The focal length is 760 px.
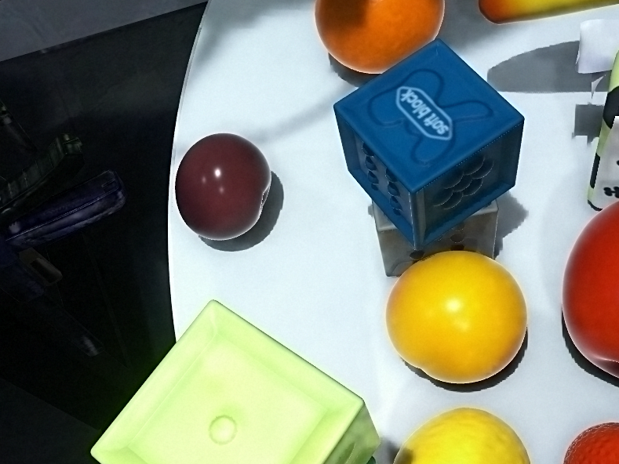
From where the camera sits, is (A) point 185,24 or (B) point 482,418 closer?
(B) point 482,418

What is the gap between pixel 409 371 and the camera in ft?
1.199

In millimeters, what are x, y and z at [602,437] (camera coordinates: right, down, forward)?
(112, 79, 297)

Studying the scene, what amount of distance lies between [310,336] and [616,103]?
0.177 meters

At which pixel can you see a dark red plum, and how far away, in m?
(226, 174), 0.370 m

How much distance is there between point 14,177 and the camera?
1.478ft

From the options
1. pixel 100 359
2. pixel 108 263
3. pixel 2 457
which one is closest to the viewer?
pixel 100 359

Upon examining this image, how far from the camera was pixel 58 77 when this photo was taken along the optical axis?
1.497 metres

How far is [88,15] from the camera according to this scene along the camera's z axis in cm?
147.0

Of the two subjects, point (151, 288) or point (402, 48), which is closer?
point (402, 48)

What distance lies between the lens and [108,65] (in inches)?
58.60

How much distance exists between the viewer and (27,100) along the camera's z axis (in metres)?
1.484

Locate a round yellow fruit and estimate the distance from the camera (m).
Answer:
(465, 320), 0.317 m

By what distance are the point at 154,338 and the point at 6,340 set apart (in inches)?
18.04

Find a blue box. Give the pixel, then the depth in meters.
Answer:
[424, 154], 0.293 meters

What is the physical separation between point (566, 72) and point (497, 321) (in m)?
0.178

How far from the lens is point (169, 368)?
0.702 feet

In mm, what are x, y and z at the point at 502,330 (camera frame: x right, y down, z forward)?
(80, 41, 320)

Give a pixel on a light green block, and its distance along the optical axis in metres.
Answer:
(276, 440), 0.201 metres

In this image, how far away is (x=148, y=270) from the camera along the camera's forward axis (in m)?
1.266

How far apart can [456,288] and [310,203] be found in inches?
4.71
